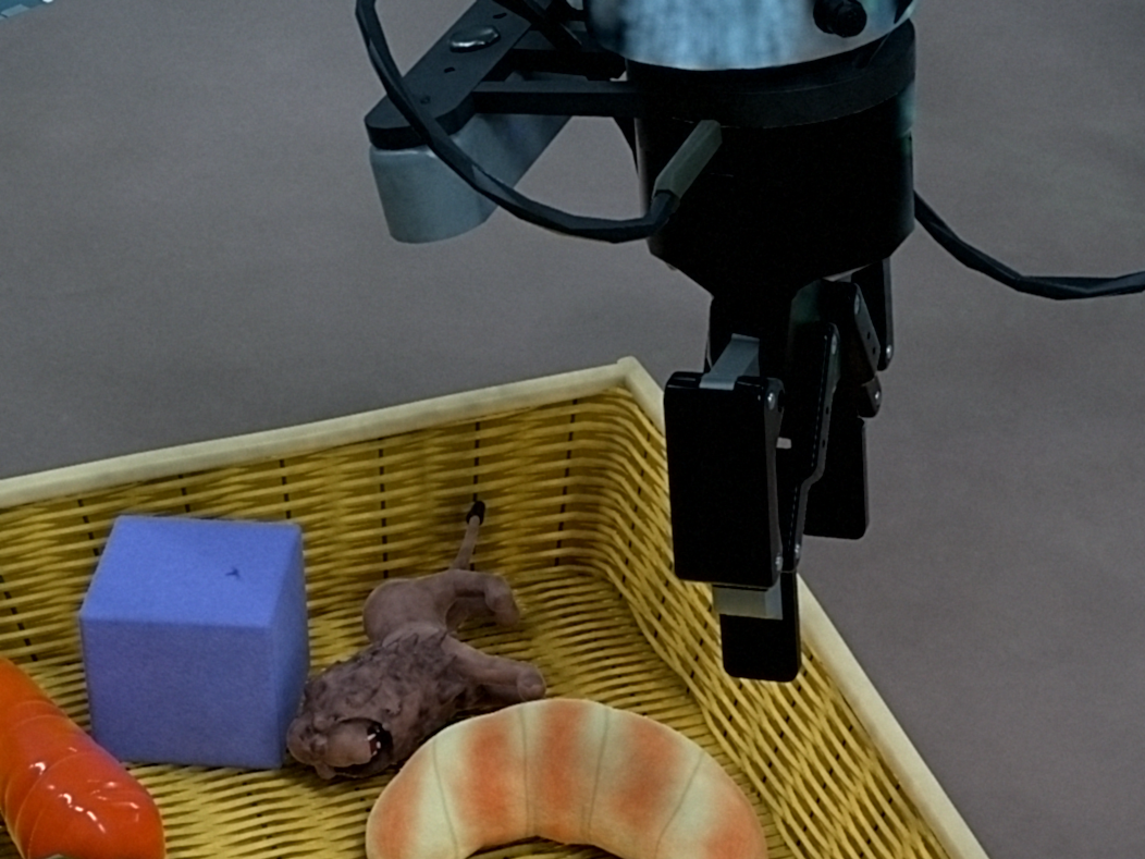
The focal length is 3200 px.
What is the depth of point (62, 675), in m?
1.10
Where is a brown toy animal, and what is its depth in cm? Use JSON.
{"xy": [366, 712], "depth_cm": 102.6}
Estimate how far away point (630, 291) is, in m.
1.33
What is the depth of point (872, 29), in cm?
80.9
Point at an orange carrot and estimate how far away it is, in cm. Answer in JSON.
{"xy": [115, 853], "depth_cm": 97.1}
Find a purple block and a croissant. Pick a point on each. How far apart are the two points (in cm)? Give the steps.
Purple block: pixel (197, 605), depth ≈ 102.5 cm
Croissant: pixel (479, 794), depth ≈ 100.4 cm
Difference across the image ≈ 11.0 cm
Depth difference = 102.5 − 100.4 = 2.1 cm
Total distance = √(difference across the image² + depth difference²) = √(11.0² + 2.1²) = 11.2 cm
